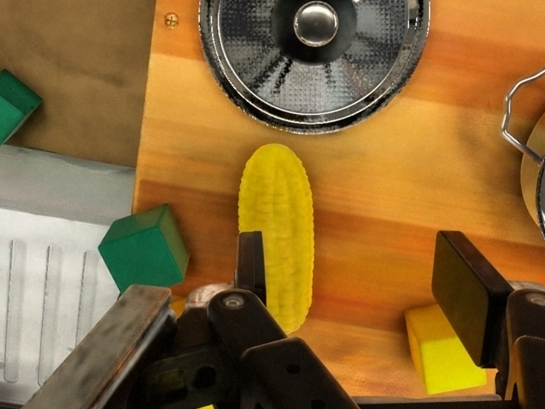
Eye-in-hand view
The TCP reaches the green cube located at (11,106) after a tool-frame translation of 0.171 m to the left, 0.011 m up and 0.167 m forward.
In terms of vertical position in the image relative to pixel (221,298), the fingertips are further up.
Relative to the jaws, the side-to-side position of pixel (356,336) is 0.025 m to the right.
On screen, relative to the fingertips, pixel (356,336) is lower.
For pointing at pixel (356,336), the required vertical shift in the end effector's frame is down.
